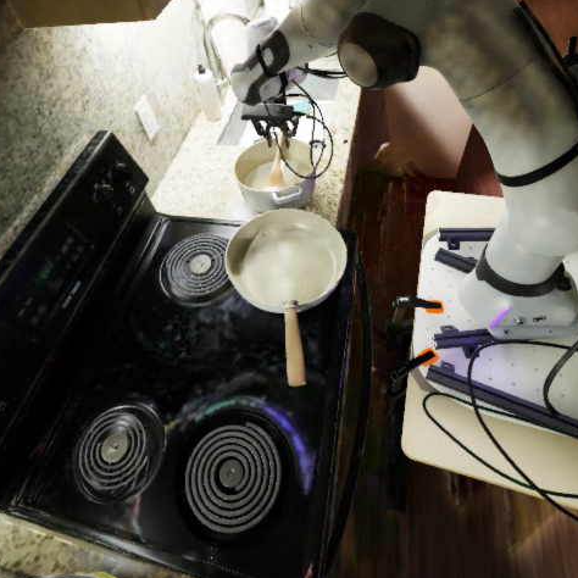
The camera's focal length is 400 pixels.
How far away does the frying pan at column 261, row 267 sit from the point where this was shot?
97.5cm
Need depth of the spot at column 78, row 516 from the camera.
73.4cm
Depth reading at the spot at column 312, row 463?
75.3cm
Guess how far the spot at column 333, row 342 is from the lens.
87.2cm
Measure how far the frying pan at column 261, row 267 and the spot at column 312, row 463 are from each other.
44.2cm
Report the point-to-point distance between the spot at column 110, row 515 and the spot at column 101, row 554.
8.6cm
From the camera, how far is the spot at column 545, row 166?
51.2cm
